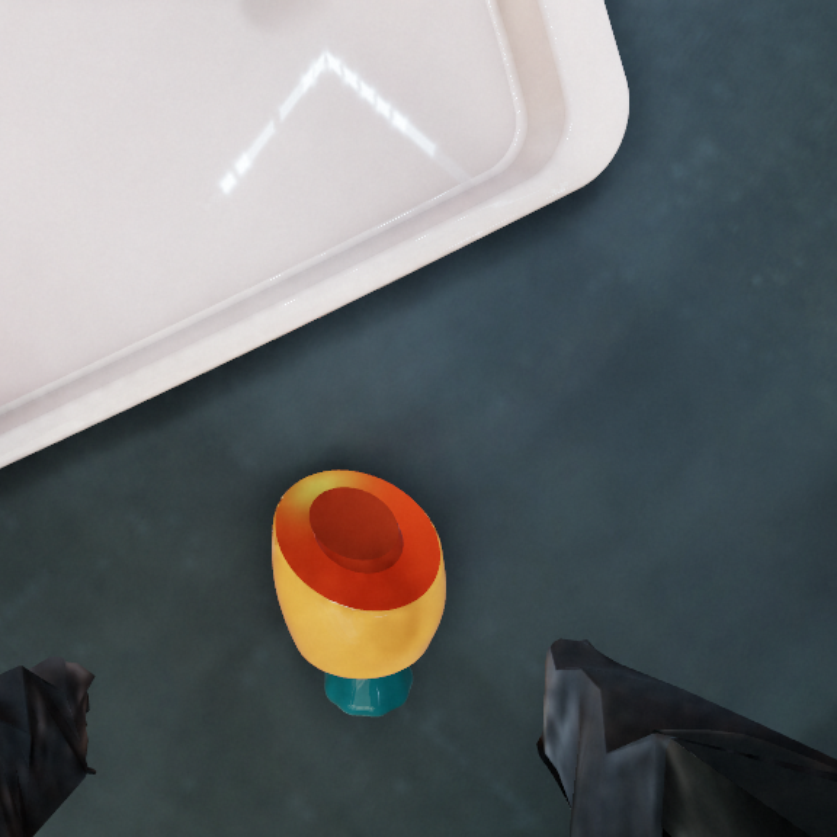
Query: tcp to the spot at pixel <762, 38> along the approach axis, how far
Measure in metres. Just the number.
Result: 0.059
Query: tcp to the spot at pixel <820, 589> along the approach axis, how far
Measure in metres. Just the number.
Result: 0.059
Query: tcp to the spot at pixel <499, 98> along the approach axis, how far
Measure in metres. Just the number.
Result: 0.056
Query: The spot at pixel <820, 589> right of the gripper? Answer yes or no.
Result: Yes
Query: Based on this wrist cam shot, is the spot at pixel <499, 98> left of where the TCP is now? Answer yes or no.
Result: No
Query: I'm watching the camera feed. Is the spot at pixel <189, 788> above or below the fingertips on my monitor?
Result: Below
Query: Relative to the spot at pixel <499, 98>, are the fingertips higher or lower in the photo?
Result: Lower
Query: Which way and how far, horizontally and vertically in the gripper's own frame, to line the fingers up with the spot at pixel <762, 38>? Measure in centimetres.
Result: right by 9.9; up by 12.3
